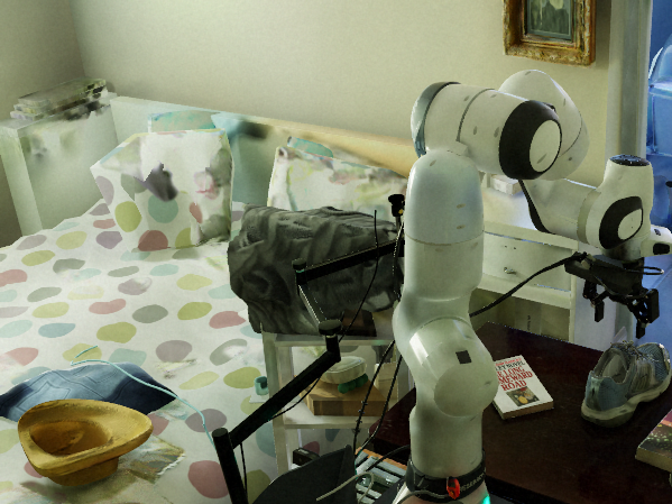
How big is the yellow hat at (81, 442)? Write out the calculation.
Real size ≈ 31.3 cm
Edges: (20, 442), (144, 442)
Size in pixels = 144 − 20 = 124 px
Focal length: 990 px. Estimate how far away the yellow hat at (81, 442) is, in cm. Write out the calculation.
Distance from the camera = focal length × real size / size in pixels = 990 × 31.3 / 124 = 249.9 cm
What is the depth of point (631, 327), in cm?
354.0
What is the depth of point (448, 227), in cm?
130.9
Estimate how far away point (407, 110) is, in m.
3.395
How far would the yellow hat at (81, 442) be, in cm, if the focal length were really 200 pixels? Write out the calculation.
Distance from the camera = focal length × real size / size in pixels = 200 × 31.3 / 124 = 50.5 cm
